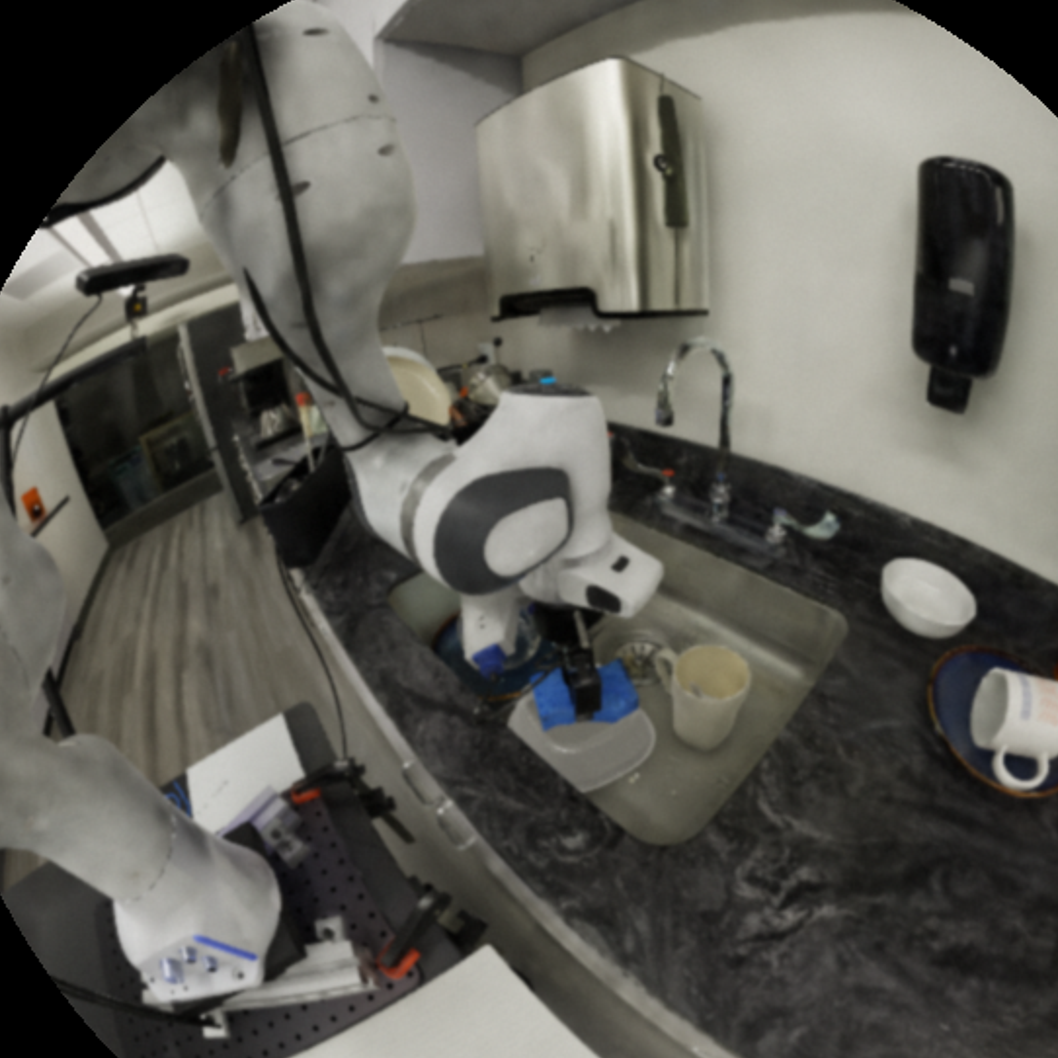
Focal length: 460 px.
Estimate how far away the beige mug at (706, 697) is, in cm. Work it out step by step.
True size: about 13.3 cm
Edges: (700, 644), (712, 749)
Apparent size = sqrt((712 - 700)^2 + (749 - 644)^2) = 106 px
Distance from the camera = focal length * true size / apparent size = 460 * 13.3 / 106 = 57.7 cm
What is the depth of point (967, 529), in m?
0.465
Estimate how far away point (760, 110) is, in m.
0.338
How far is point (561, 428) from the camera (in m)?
0.300
